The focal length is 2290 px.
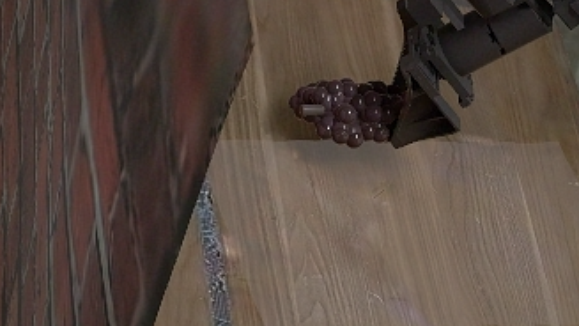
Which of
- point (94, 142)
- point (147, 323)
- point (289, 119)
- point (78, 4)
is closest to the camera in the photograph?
point (147, 323)

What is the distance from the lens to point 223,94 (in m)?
1.034

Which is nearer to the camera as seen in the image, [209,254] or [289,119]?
[209,254]

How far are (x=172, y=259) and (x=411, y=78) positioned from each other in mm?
1248

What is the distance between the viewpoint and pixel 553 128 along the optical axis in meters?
2.586

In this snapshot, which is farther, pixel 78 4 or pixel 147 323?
pixel 78 4

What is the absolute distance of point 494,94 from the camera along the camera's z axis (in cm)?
260.4

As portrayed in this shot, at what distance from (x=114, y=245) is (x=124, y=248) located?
0.025 metres

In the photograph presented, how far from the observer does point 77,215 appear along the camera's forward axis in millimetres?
1314

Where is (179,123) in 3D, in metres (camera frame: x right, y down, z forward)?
(-0.053, -0.019, 1.099)

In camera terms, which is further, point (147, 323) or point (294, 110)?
point (294, 110)

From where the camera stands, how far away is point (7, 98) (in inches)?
72.80

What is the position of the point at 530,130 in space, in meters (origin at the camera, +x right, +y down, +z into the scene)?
(0.270, -0.037, 2.571)

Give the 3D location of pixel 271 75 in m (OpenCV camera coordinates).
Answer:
(-0.019, -0.096, 2.509)

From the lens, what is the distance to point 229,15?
3.430 ft

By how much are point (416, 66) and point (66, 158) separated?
0.945 m

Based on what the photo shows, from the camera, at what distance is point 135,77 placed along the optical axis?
1.198m

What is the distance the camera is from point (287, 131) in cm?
244.0

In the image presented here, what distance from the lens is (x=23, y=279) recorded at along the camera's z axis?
5.226 ft

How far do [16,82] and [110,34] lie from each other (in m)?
0.548

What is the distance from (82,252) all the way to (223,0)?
0.274m

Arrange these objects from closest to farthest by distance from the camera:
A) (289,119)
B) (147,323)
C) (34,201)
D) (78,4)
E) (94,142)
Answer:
(147,323)
(94,142)
(78,4)
(34,201)
(289,119)

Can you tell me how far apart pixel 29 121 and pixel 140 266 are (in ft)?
1.884
